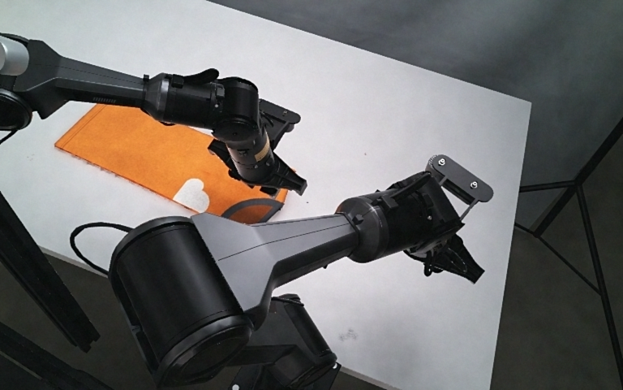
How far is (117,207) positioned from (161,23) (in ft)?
1.64

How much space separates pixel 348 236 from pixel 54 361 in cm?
55.7

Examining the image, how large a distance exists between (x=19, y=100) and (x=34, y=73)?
1.30 inches

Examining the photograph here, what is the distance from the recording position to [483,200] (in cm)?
58.4

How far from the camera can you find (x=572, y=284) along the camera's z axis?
1.72 meters

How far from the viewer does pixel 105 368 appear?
1.42m

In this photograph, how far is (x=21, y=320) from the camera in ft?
4.83

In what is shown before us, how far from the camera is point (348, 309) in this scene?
2.623 feet

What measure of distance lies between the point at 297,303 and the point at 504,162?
63.1 centimetres

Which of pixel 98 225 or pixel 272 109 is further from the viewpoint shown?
pixel 272 109

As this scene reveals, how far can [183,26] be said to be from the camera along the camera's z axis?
115.6cm

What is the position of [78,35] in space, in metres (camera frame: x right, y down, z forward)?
(-0.508, -0.347, 1.105)

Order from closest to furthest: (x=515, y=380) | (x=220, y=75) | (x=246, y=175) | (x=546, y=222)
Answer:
(x=246, y=175), (x=220, y=75), (x=515, y=380), (x=546, y=222)

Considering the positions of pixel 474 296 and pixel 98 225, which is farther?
pixel 474 296

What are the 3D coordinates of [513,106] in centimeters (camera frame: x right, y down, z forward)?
(43.9, -19.2, 110.7)

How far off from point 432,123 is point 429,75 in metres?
0.15

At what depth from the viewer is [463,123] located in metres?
1.06

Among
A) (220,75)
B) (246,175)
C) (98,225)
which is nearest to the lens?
(98,225)

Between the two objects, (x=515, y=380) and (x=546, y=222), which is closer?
(x=515, y=380)

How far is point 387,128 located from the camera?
3.388 ft

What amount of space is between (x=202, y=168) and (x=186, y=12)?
47.6 cm

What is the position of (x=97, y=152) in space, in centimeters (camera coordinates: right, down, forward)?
(-38.6, -7.7, 91.7)

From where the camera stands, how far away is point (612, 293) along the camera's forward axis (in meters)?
1.71
